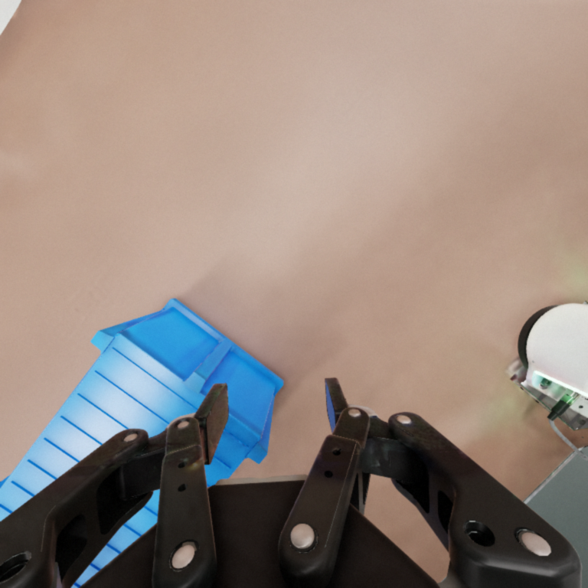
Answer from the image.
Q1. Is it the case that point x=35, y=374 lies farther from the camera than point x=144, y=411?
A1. yep

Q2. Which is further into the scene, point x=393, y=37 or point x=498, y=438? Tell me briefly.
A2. Of the pair point x=393, y=37 and point x=498, y=438, the one farther out is point x=498, y=438.

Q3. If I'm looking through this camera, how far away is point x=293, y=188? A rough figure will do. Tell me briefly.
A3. The camera sees point x=293, y=188 at a depth of 0.43 m.

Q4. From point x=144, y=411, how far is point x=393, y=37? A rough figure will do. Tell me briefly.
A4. In the real scene, point x=144, y=411 and point x=393, y=37 are separated by 0.65 m, point to point.

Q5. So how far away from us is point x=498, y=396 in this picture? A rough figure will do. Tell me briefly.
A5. Along the camera's viewing axis, point x=498, y=396 is 0.47 m out.

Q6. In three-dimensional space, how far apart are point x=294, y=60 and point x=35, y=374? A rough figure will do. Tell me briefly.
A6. distance from point x=294, y=60 to point x=35, y=374 is roughly 0.69 m

